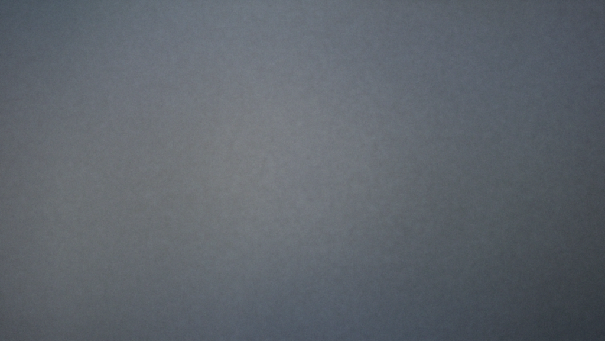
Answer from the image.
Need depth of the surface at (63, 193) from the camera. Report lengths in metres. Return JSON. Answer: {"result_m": 0.268}
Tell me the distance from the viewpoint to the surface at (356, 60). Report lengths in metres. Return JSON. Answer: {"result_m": 0.276}
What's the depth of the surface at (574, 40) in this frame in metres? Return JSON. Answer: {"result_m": 0.277}
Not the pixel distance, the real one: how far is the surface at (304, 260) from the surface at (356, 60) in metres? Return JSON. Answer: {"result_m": 0.081}
